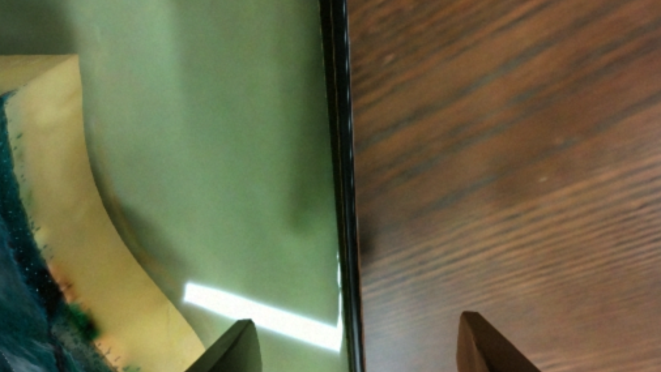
### Estimate, in the real 3D scene, the distance from the point at [46, 316] to the point at [136, 210].
A) 1.0 centimetres B) 0.6 centimetres C) 2.9 centimetres D) 1.7 centimetres
C

### Camera distance of the point at [136, 210]?
A) 33.8 centimetres B) 11.5 centimetres C) 19.7 centimetres D) 58.0 centimetres
B

### If I drew a straight line from the point at [548, 278] to the point at [195, 139], how long would it be?
A) 20.0 centimetres B) 30.2 centimetres C) 8.8 centimetres D) 13.3 centimetres
C

### Are the camera and the point at [46, 316] separated by more than 7 centimetres?
A) Yes B) No
A

### Quick one: depth of the point at [622, 218]?
A) 6.6 centimetres B) 16.0 centimetres C) 4.2 centimetres D) 10.3 centimetres
D

### What's the camera's distance to the point at [494, 216]?
A) 10.8 centimetres B) 5.1 centimetres
A

### please estimate depth for the point at [548, 278]
A) 5.2 centimetres B) 11.3 centimetres C) 2.4 centimetres
B

